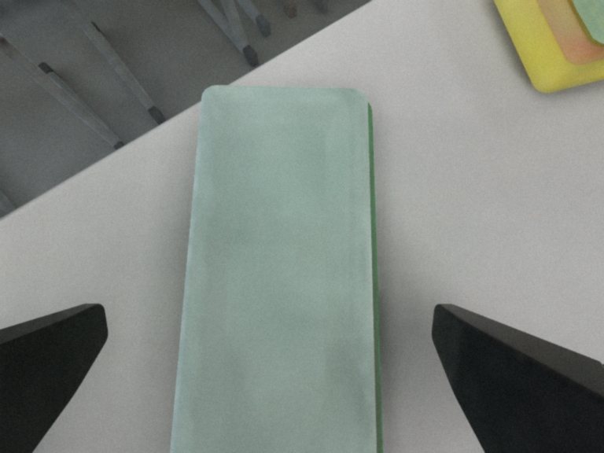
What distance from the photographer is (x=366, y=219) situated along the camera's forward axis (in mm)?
113

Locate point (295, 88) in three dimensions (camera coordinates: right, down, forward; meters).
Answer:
(-0.002, -0.051, 0.120)

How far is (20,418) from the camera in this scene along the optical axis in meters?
0.06

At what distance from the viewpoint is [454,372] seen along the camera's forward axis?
73 millimetres

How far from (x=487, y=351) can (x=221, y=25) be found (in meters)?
1.23

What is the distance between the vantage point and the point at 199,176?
0.369 ft

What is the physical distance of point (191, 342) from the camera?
0.10 m

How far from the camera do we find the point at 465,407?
69 mm

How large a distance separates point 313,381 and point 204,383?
1.31 inches

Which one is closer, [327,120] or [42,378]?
[42,378]

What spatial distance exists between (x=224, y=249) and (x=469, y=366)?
0.07m

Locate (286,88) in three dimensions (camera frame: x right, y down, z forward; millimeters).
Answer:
(-6, -51, 119)

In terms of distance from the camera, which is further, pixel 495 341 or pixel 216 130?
pixel 216 130

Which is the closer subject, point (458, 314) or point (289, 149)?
point (458, 314)

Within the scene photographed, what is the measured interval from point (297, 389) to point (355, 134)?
87 mm

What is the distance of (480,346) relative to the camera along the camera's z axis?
64 mm

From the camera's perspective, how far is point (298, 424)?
0.313ft

